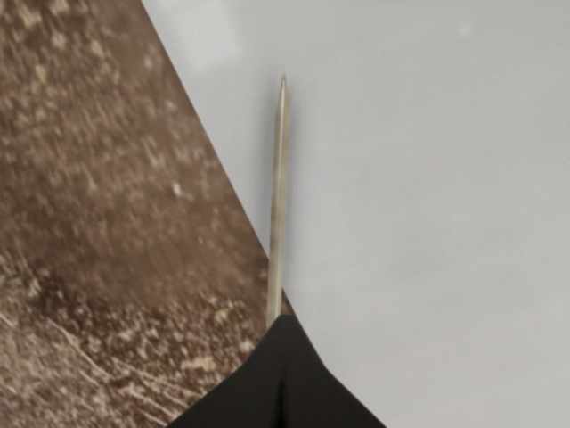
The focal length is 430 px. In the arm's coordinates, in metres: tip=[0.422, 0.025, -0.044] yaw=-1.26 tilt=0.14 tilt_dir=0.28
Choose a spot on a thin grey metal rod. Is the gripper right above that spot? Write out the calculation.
Thin grey metal rod: at (272, 300)
Spot straight below the gripper: (289, 274)
Gap right in the image ≈ -0.006 m
Gap up in the image ≈ -0.004 m
Image right, in the arm's axes = (cos(yaw), sin(yaw)) = (cos(-1.26), sin(-1.26)) = (0.306, -0.952)
Image up, in the arm's axes = (-sin(yaw), cos(yaw)) = (0.952, 0.306)
Move = gap right × image right + gap up × image up = -0.006 × (0.306, -0.952) + (-0.004) × (0.952, 0.306) = (-0.006, 0.004) m
Goal = tip + move = (0.422, 0.025) + (-0.006, 0.004) = (0.416, 0.029) m
Distance to move = √((-0.006)² + 0.004²) = 0.007 m
Lined up (within 0.02 m)? 0.007 < 0.02, so yes
